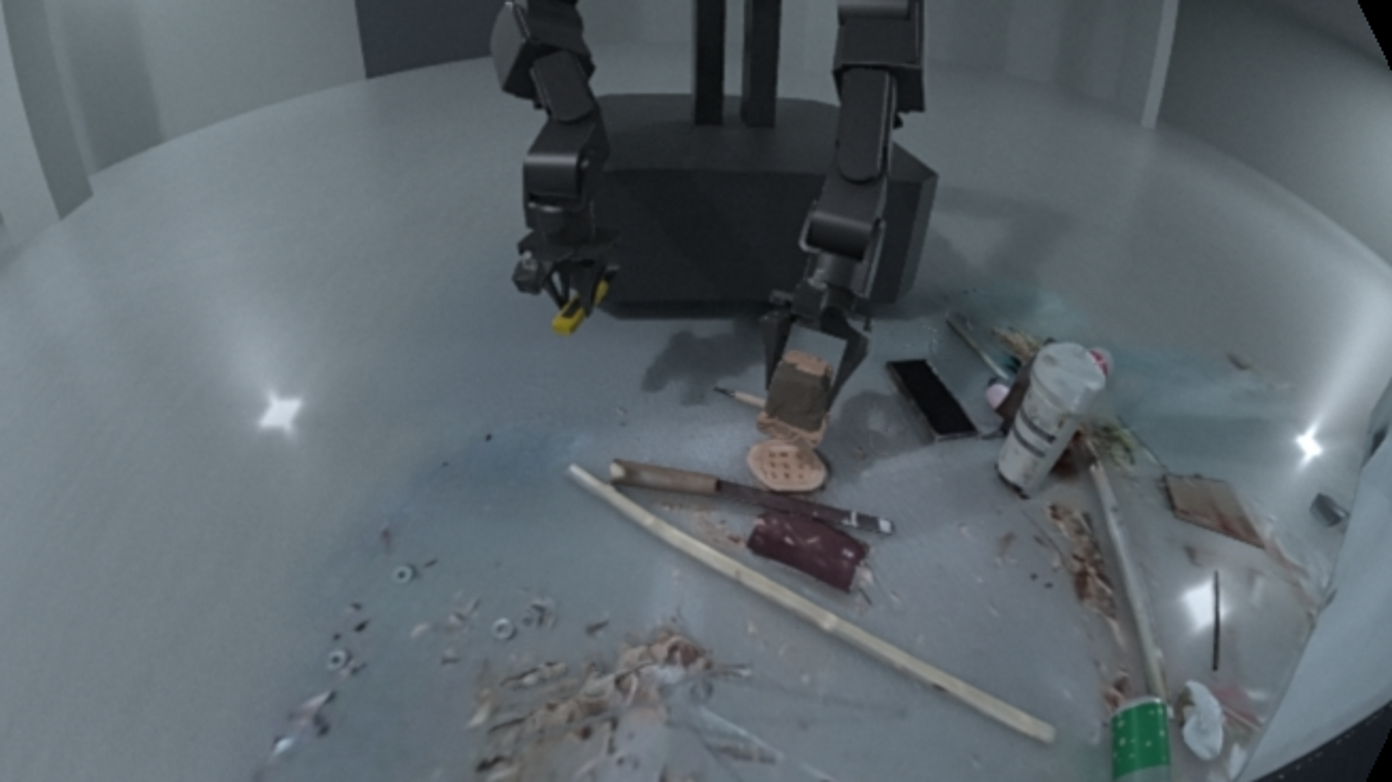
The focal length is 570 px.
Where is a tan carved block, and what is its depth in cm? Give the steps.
Pixel: (798, 409)
Endpoints: (784, 441), (818, 354)
Apparent size = √((818 − 784)² + (441 − 354)²) = 93 px
Physical size ≈ 9.5 cm
Depth = focal length × physical size ÷ apparent size = 570 × 9.5 ÷ 93 = 58.2 cm
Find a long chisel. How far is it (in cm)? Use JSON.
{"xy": [829, 513], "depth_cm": 59.0}
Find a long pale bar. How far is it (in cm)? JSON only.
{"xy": [1146, 636], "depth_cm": 40.1}
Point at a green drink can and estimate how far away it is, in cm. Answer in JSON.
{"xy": [1150, 757], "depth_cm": 27.9}
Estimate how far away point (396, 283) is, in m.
1.035
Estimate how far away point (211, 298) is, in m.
1.063
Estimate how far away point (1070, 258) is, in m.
1.138
